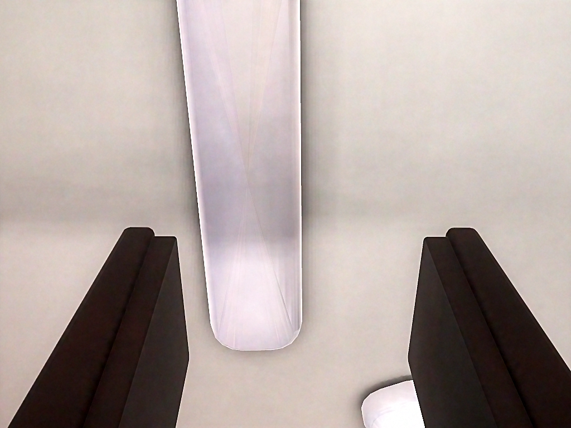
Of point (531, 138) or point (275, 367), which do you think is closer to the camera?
point (531, 138)

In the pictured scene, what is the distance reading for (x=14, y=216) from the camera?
4.88 inches

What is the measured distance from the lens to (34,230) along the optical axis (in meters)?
0.126

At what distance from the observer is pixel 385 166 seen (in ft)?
0.390

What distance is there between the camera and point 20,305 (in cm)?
13.6

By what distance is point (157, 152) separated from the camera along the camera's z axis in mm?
117

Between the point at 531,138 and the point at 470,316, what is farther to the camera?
the point at 531,138

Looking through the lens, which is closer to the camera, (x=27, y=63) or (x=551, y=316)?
(x=27, y=63)

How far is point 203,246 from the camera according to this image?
0.394 feet

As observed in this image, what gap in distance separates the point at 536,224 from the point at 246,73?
0.070 m

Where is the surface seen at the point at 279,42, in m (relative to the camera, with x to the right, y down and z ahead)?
(-0.001, -0.029, 0.099)

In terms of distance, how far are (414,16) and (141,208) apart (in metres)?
0.065

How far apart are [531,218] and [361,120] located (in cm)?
4.3

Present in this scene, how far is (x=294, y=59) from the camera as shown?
10.1cm

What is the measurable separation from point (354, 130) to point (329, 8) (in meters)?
0.024

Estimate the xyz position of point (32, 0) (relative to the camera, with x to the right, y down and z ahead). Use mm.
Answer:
(-44, -37, 103)

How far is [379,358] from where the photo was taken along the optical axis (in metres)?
0.145

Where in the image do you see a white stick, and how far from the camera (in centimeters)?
(243, 244), 11.9 centimeters
